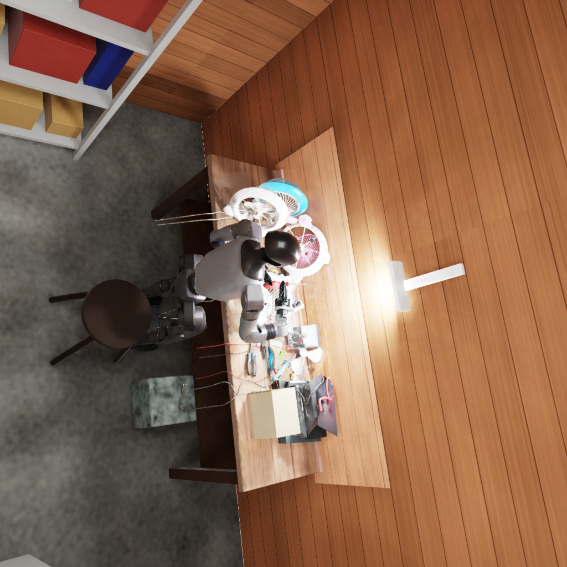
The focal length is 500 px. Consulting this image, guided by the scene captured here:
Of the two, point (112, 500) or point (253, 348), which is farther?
point (112, 500)

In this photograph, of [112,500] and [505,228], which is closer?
[505,228]

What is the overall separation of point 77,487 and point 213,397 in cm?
73.2

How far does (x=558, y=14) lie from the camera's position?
1.598 meters

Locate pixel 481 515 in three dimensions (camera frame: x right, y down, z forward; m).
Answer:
(0.673, 0.788, 1.712)

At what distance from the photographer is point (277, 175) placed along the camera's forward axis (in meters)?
2.611

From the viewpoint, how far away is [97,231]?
8.706ft

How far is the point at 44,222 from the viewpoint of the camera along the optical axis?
2489 mm

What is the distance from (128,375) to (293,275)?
994 millimetres

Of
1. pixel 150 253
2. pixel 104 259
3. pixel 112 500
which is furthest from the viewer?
pixel 150 253

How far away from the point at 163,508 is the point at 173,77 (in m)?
2.287

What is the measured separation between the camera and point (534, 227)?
1.624 meters

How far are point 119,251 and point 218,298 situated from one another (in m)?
1.027

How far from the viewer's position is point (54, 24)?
76.21 inches

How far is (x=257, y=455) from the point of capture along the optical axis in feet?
6.951

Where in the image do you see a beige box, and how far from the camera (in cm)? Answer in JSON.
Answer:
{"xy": [280, 419], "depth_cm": 203.9}

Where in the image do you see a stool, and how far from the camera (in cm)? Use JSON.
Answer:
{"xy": [125, 314], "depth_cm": 218.5}

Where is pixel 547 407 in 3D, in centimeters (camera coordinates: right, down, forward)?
(82.1, 38.5, 156.6)

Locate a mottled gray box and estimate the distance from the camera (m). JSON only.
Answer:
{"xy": [158, 397], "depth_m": 2.418}

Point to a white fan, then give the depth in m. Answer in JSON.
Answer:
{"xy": [242, 212], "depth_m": 2.383}

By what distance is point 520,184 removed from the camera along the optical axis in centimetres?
166.5
